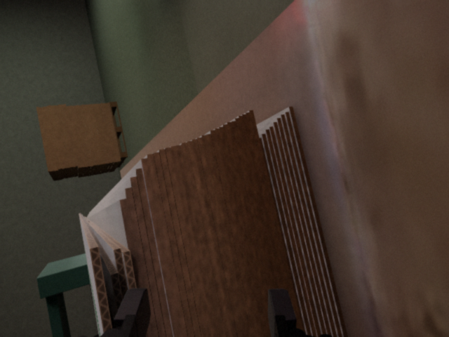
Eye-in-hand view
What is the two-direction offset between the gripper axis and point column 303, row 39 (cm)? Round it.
Go 8 centimeters right and 12 centimeters up.

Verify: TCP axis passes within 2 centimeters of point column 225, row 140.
No.

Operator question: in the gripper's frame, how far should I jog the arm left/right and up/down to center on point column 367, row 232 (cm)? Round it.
Move 13 centimeters right and 4 centimeters down.

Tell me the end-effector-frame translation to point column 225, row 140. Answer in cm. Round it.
1 centimeter right, 4 centimeters up, 15 centimeters forward.

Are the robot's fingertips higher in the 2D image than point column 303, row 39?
No.

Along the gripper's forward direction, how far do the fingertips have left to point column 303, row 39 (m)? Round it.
0.21 meters.

